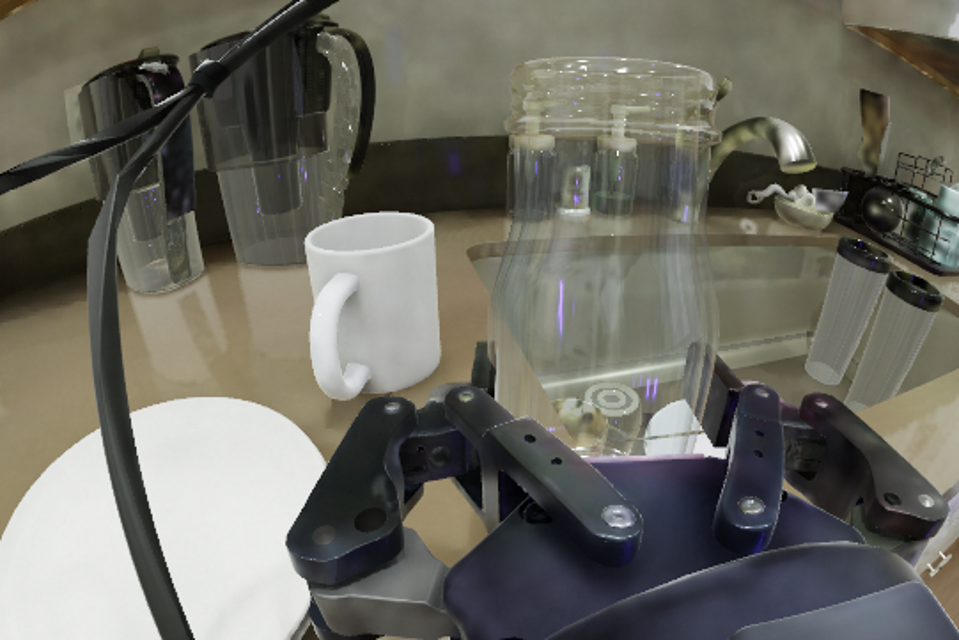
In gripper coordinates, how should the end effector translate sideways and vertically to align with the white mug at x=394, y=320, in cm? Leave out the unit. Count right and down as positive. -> [-9.7, 2.0]
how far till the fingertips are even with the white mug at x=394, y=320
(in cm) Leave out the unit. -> 9.9
